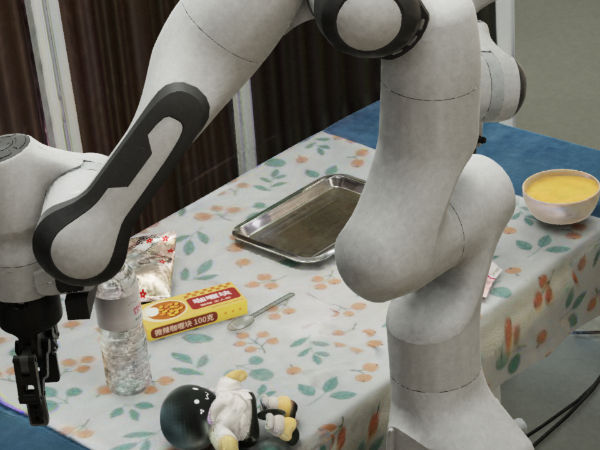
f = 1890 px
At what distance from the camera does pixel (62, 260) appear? It's roughly 1.99m from the lens.
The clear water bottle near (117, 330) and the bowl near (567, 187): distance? Estimated: 0.77m.
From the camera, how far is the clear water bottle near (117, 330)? 2.47m or so.
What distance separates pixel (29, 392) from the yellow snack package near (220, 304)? Around 0.57m, point to point.
